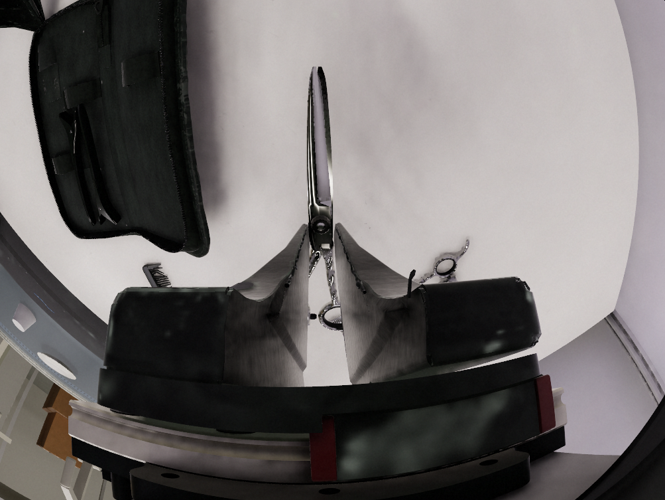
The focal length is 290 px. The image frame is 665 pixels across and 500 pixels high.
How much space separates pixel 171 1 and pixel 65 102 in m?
0.150

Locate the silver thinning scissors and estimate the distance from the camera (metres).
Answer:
(424,279), 0.271 metres

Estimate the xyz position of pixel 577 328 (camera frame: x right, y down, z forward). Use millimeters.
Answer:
(448, 143, 378)

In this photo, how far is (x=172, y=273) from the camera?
25.9 cm

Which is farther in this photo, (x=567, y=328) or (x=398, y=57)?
(x=567, y=328)

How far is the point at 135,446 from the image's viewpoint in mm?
27

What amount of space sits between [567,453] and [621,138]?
1.183 ft

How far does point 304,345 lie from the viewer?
116 millimetres

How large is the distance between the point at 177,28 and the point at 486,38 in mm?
205

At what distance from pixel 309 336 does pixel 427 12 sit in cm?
33.0

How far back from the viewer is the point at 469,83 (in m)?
0.171

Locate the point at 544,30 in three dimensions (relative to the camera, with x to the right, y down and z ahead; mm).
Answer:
(171, -176, 138)

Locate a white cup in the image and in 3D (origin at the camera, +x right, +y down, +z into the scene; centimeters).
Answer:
(28, 317), at (-53.4, 11.9, 28.9)

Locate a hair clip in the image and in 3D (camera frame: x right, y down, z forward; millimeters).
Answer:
(101,192), at (-200, -50, 190)

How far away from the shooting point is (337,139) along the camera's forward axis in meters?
0.196

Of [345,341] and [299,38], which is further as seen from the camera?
[299,38]

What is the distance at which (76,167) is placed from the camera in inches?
6.75

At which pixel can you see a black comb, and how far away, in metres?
[151, 277], 0.255 metres

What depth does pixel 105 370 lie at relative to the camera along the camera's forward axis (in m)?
0.026

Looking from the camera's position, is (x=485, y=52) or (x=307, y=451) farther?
(x=485, y=52)

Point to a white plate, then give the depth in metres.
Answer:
[52,364], 0.392 metres

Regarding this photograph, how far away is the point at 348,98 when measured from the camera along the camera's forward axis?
17.9cm
